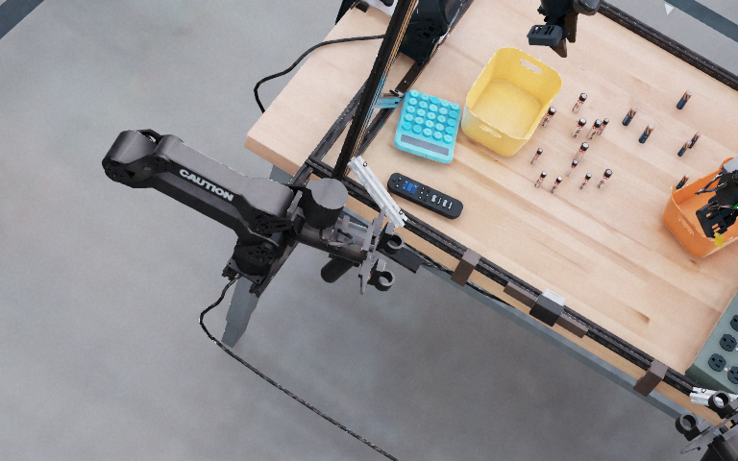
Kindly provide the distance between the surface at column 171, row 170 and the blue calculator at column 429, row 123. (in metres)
About 0.60 meters

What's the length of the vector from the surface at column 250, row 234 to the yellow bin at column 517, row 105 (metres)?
About 0.72 meters

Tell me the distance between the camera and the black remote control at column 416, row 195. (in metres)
About 2.43 meters

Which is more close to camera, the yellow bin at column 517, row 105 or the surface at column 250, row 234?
The surface at column 250, row 234

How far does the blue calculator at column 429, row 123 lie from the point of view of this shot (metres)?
About 2.52 meters

